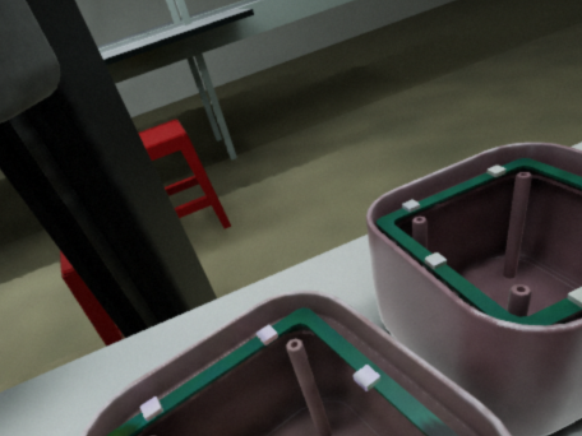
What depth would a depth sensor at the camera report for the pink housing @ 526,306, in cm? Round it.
Close to 11 cm.
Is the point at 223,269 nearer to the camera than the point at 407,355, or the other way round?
The point at 407,355 is nearer.
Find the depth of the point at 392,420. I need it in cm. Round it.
12 cm or so.
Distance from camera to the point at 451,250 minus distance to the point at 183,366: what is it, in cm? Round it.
Roughly 7 cm farther from the camera.
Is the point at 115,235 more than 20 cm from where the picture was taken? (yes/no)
yes
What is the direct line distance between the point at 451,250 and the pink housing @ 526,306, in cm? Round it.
Somewhere around 8 cm.
